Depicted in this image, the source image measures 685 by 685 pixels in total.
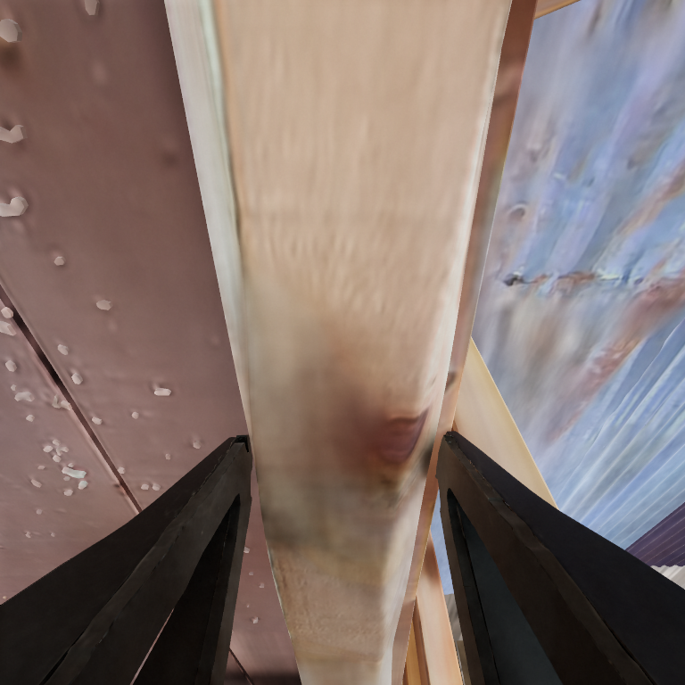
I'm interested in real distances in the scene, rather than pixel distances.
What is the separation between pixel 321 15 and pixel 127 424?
169mm

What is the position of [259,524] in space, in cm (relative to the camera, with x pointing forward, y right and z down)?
(21.0, -4.7, 10.4)

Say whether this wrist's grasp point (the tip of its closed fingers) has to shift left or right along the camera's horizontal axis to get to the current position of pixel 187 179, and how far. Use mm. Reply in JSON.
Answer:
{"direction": "left", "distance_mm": 44}

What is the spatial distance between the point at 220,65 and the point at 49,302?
4.77 inches

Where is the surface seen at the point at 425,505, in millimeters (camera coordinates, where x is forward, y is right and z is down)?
(216, 48, 96)

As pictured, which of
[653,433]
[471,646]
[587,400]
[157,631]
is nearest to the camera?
[157,631]

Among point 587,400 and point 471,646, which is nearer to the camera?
point 471,646

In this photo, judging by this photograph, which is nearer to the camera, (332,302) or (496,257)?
(332,302)

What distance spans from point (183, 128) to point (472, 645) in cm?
13.6

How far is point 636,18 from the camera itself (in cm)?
42.7

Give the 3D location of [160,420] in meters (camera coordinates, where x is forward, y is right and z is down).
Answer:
(0.161, -0.080, 0.034)

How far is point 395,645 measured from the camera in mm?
359

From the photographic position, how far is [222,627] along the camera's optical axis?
7.4cm

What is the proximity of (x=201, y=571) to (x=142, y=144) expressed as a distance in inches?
4.19

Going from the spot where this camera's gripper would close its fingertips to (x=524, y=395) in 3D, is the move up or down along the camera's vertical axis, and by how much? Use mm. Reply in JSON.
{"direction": "down", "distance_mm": 102}

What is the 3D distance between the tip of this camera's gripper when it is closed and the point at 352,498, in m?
0.01

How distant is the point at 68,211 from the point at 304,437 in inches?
3.92

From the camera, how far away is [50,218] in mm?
111

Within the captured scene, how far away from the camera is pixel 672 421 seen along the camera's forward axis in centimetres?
117.5

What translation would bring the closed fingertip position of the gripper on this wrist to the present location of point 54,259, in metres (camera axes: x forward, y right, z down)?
(0.021, -0.093, -0.056)

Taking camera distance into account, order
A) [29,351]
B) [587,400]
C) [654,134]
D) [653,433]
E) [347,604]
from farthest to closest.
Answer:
[653,433]
[587,400]
[654,134]
[29,351]
[347,604]

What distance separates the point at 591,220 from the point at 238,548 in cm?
70.4

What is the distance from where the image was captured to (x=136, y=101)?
0.305ft

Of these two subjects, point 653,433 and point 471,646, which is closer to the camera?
point 471,646

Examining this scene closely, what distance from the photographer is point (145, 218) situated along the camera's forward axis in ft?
0.36

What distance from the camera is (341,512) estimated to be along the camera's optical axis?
3.55 inches

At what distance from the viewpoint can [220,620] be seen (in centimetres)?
7.4
